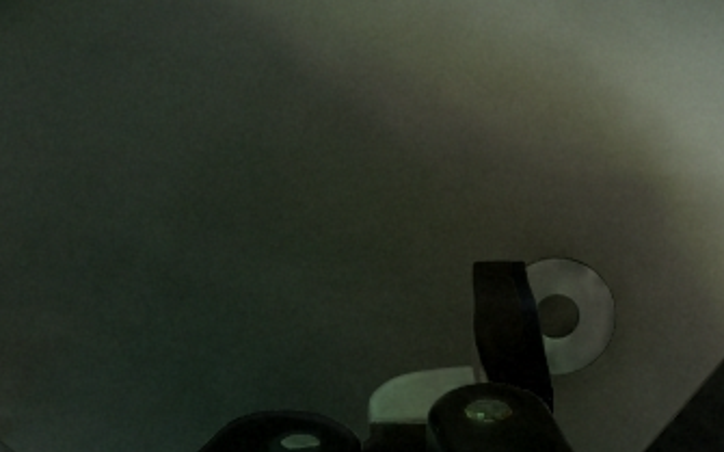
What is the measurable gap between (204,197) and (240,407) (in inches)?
1.41

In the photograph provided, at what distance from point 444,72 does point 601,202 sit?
0.110 feet

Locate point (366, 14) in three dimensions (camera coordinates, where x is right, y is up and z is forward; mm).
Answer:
(1, 34, 206)

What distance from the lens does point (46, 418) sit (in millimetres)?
219

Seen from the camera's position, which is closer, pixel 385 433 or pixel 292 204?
pixel 385 433

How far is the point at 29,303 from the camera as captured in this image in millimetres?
216

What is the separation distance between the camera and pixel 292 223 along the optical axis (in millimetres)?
212

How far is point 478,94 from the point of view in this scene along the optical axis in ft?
0.679

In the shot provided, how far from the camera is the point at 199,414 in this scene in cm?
21.7

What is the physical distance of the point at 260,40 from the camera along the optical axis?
20.7 centimetres

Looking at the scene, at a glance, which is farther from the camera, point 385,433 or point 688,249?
point 688,249

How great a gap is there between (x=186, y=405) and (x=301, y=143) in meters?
0.048

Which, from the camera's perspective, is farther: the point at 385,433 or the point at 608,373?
the point at 608,373

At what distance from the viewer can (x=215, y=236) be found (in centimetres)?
21.3

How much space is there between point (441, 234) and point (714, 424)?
92.8 centimetres

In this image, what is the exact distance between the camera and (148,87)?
0.687 feet

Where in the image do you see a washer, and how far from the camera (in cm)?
(595,303), 20.9 cm

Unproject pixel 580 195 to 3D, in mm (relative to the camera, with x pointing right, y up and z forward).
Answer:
(36, 5, 209)
